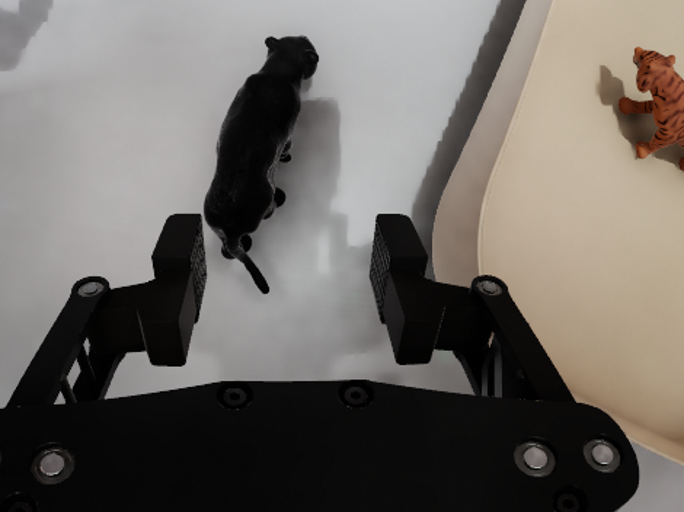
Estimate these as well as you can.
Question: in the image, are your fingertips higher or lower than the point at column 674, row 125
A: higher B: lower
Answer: B: lower

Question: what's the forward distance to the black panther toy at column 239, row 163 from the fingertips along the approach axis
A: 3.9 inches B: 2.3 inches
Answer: B: 2.3 inches

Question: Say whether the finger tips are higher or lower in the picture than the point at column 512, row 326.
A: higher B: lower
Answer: A: higher

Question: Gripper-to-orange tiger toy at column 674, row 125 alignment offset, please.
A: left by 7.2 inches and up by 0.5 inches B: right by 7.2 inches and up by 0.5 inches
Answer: B: right by 7.2 inches and up by 0.5 inches

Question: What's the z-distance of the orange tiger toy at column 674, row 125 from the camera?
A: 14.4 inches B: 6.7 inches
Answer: B: 6.7 inches

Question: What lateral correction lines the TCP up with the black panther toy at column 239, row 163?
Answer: left by 0.6 inches

